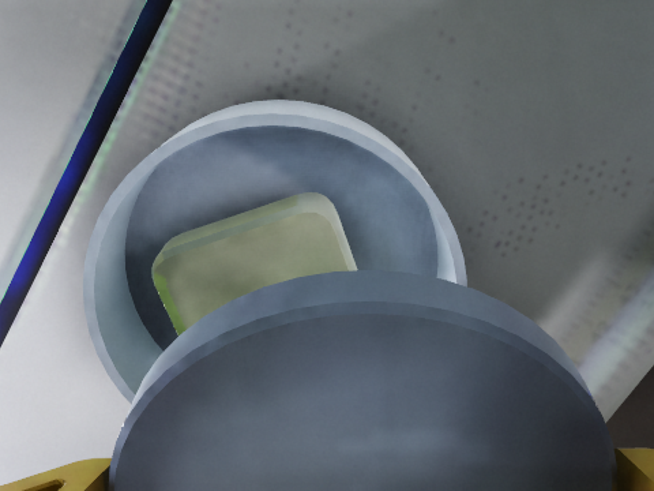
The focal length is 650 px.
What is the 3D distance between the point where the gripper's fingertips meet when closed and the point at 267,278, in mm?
37

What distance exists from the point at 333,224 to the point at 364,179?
0.050 ft

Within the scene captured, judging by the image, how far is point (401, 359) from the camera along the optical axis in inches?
2.95

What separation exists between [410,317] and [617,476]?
41mm

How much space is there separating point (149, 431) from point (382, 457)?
2.9cm

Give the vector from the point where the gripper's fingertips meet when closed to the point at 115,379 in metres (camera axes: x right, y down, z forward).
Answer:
(-0.042, -0.011, 0.021)

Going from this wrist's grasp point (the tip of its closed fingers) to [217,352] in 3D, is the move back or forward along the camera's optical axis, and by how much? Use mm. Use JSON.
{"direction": "back", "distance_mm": 19}

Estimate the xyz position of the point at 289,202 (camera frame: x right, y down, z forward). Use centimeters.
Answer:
(-0.7, -0.8, 11.5)

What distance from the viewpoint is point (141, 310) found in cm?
13.0

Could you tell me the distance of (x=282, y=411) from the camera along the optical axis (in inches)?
3.10

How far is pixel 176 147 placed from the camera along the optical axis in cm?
10.1

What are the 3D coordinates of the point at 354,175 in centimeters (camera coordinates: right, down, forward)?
(0.5, -1.3, 12.2)

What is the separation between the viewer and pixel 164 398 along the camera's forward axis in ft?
0.256

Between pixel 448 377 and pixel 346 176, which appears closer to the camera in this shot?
pixel 448 377

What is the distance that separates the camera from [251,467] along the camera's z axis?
0.083 metres

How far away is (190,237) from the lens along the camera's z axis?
11.6 cm

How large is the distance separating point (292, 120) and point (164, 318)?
5.3 cm

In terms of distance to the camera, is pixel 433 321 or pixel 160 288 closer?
pixel 433 321

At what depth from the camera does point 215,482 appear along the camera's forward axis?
0.277 feet

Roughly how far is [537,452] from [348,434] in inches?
0.95

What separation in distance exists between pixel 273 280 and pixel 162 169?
0.030 metres

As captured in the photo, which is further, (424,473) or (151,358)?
(151,358)

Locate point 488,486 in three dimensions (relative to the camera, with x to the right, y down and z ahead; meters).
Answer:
(0.021, 0.031, 0.084)

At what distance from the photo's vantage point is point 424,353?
0.074 metres

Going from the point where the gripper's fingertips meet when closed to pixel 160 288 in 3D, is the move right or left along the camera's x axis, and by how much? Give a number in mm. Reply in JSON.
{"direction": "left", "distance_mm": 34}
